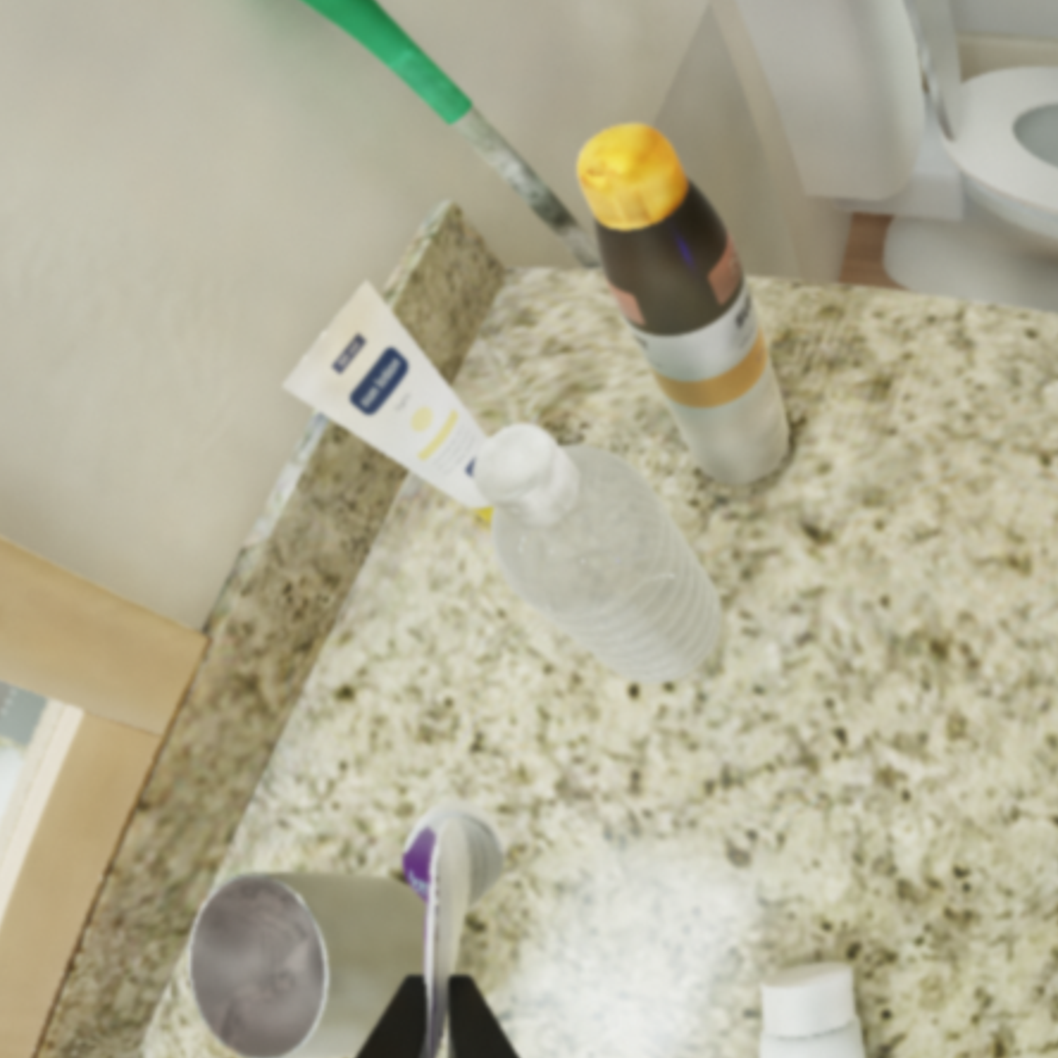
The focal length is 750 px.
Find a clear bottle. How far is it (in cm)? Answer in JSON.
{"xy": [618, 537], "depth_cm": 23.5}
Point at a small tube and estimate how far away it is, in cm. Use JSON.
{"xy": [473, 861], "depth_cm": 18.1}
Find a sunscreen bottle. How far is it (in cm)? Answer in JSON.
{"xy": [718, 365], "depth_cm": 27.5}
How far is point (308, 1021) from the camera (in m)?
0.297
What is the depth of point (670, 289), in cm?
24.3
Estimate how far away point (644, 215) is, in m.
0.223
